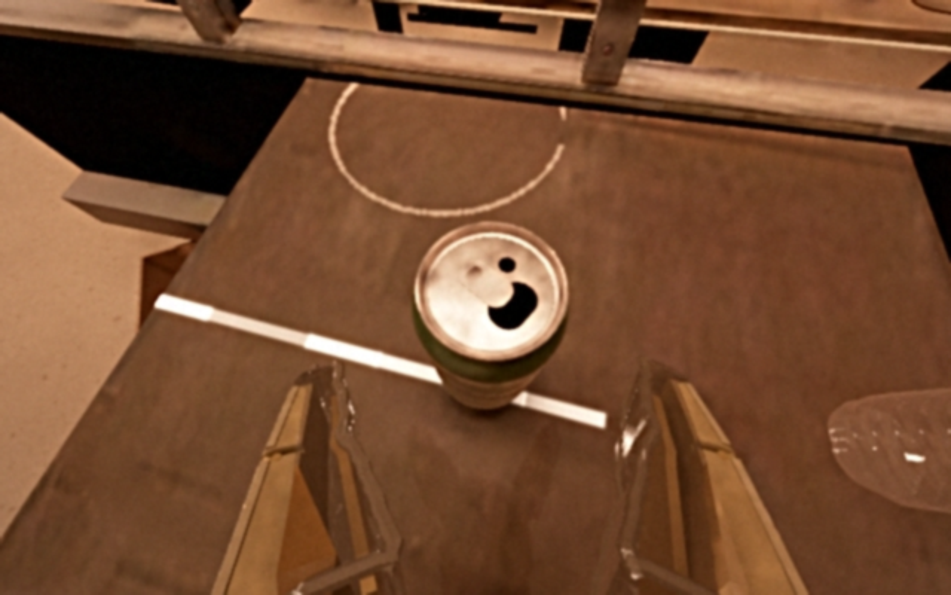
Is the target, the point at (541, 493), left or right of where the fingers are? right
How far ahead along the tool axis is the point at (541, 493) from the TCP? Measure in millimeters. 10mm
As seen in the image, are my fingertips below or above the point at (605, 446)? above
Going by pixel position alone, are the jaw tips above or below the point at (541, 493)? above
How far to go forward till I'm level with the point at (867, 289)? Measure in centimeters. 12.0cm
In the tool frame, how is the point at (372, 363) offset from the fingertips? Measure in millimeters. 82mm left, then 58mm down, then 74mm forward
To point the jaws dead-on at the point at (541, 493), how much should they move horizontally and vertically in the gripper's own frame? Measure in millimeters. 31mm right, then 104mm down
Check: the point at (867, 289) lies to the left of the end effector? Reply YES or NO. NO
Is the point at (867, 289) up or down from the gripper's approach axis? down
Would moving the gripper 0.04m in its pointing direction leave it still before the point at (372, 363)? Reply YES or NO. YES
